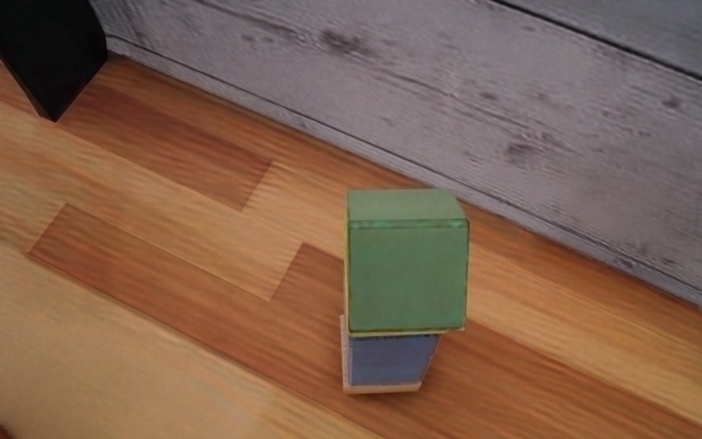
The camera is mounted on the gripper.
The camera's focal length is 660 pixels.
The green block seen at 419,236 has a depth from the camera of 0.16 meters.
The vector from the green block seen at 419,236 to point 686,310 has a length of 0.17 meters.
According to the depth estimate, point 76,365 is 0.27 meters from the camera.
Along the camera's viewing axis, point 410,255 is 0.16 meters out.
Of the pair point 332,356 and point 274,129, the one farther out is point 274,129.
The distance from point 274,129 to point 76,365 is 0.13 meters.
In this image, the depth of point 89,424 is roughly 0.26 meters.
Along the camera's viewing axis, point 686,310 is 0.28 meters out.
